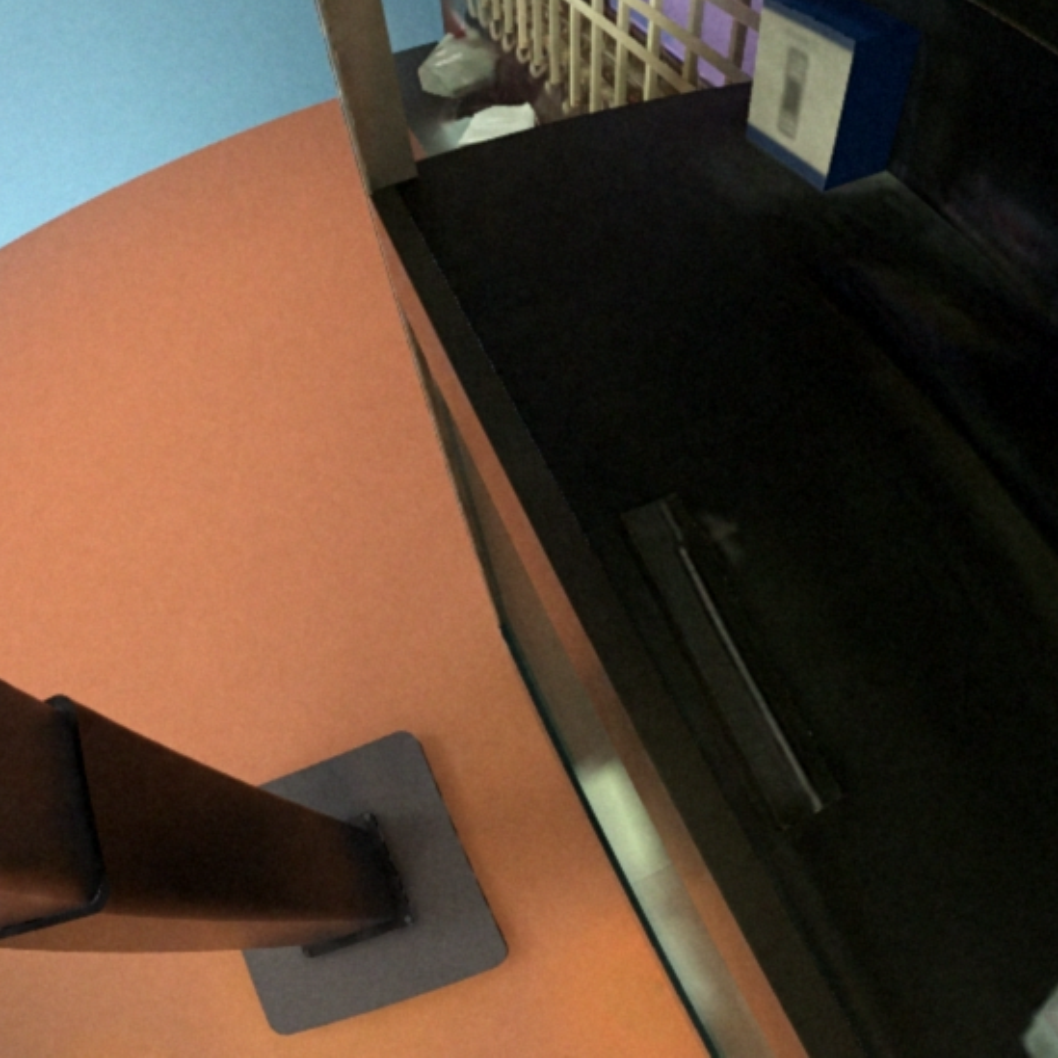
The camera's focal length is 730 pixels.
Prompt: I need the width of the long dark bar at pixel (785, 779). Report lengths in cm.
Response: About 2.9cm

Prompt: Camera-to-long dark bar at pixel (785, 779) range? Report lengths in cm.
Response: About 22.7cm

